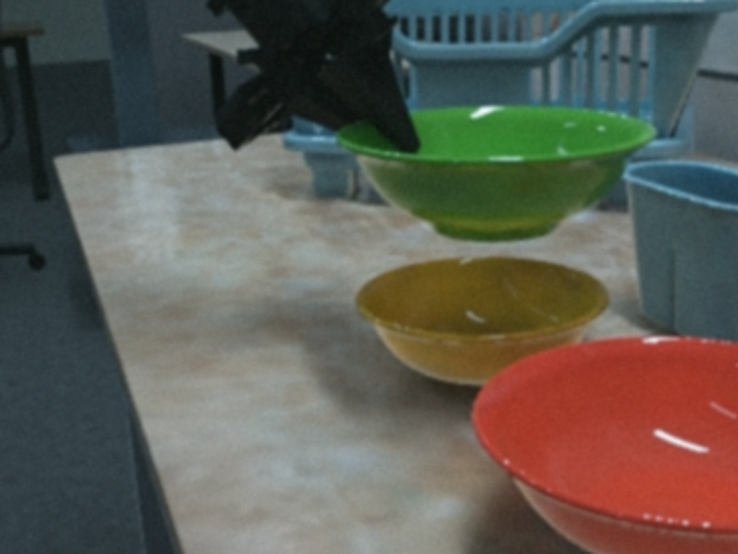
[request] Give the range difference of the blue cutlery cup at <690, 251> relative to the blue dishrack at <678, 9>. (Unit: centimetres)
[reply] about -25.1 centimetres
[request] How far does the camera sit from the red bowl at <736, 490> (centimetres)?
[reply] about 44.2 centimetres
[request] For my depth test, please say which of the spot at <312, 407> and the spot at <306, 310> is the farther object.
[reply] the spot at <306, 310>
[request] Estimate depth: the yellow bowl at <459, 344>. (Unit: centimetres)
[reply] about 53.6 centimetres
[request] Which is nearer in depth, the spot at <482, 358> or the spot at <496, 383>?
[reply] the spot at <496, 383>
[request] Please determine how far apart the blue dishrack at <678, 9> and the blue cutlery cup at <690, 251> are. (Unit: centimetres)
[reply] about 33.7 centimetres
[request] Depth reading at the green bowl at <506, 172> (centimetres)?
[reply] about 48.6 centimetres
